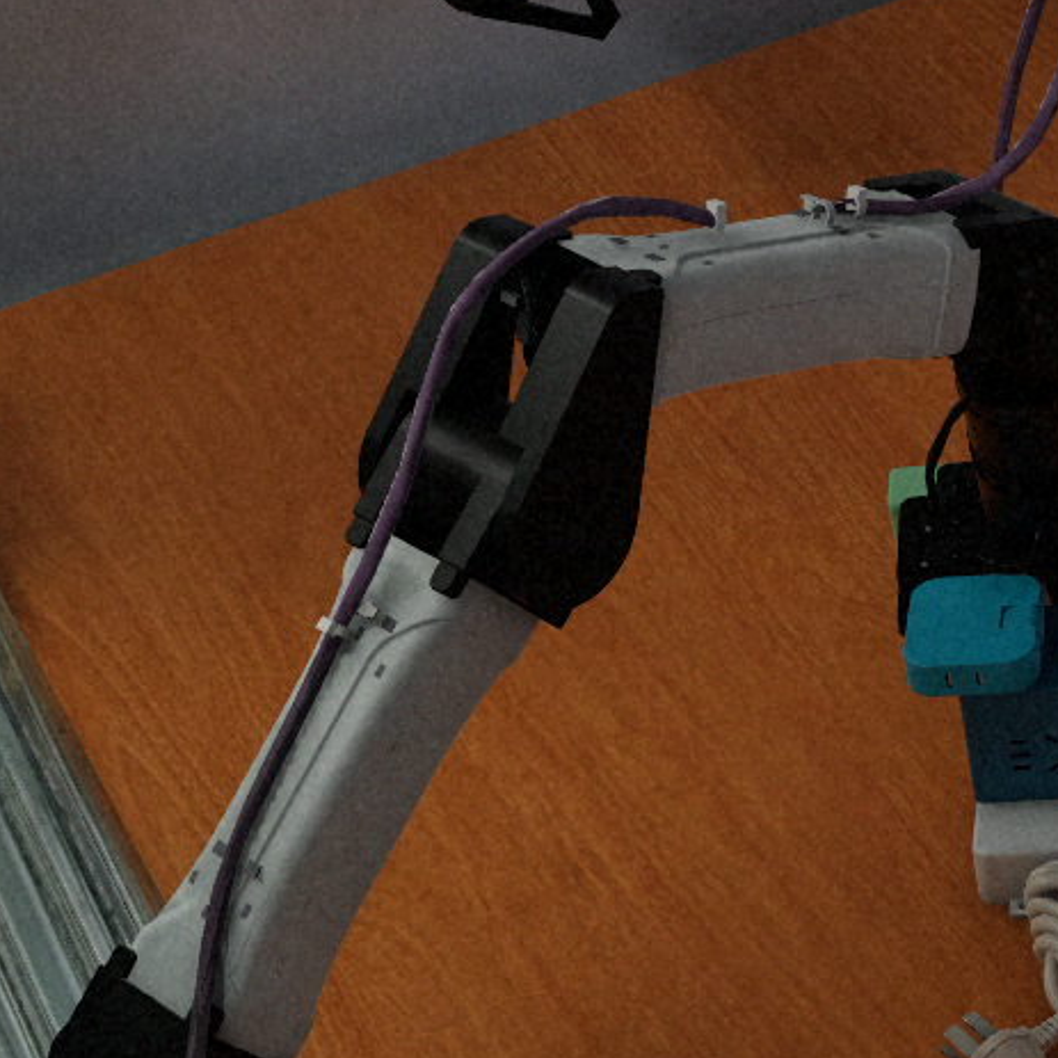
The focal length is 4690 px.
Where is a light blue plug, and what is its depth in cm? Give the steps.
Location: (983, 636)
Opposite edges: (905, 635), (1043, 635)
Size in the image = 1043 - 905 = 138 px
Real size ≈ 5.8 cm
Distance from the camera = focal length × real size / size in the image = 4690 × 5.8 / 138 = 197.1 cm
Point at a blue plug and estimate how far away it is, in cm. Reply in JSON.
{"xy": [1047, 723], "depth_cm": 195.9}
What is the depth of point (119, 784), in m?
2.144
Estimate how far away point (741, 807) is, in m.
2.061
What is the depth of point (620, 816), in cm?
206.9
